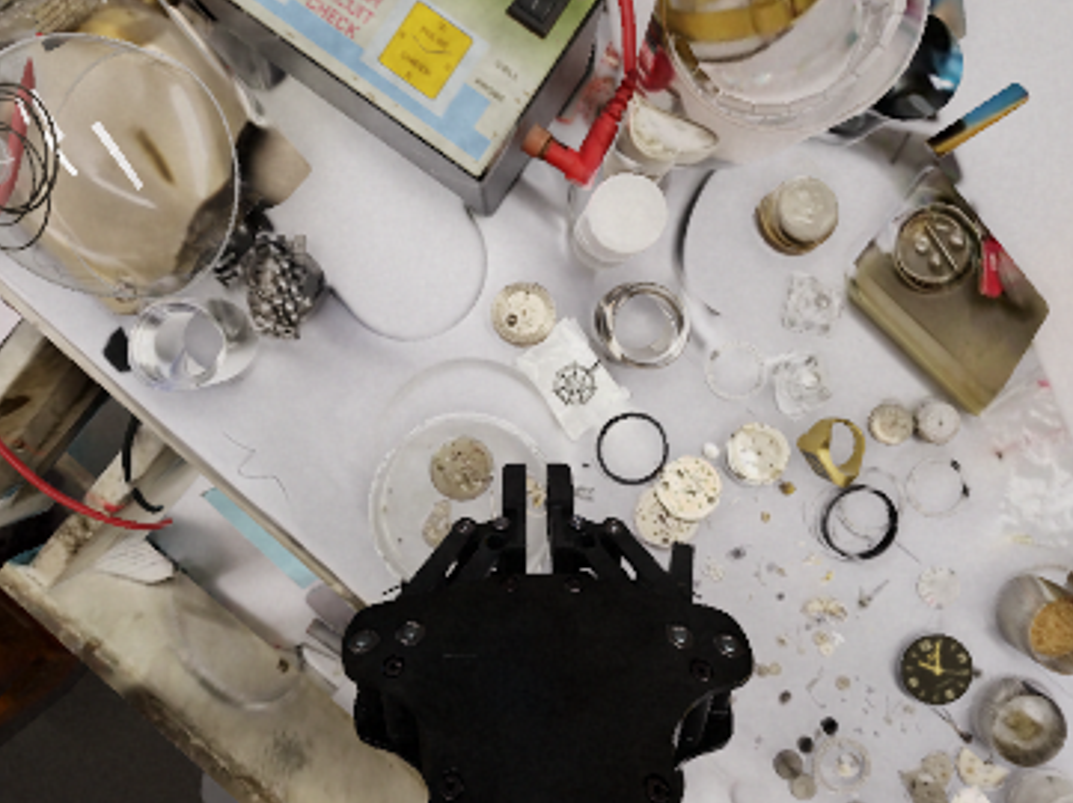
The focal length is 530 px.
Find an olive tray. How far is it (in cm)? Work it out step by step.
Position in the image: (982, 304)
Edge pixels: (886, 223), (1022, 359)
Size in pixels = √((1022 − 886)² + (359 − 223)²) = 192 px
Actual size ≈ 7.8 cm
Depth = focal length × actual size / size in pixels = 530 × 7.8 / 192 = 21.5 cm
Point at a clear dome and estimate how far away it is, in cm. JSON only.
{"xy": [52, 135], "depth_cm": 14.6}
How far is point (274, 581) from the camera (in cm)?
41.0
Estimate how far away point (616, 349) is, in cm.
19.5
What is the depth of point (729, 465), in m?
0.216
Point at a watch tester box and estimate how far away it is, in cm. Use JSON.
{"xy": [468, 52], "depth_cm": 16.7}
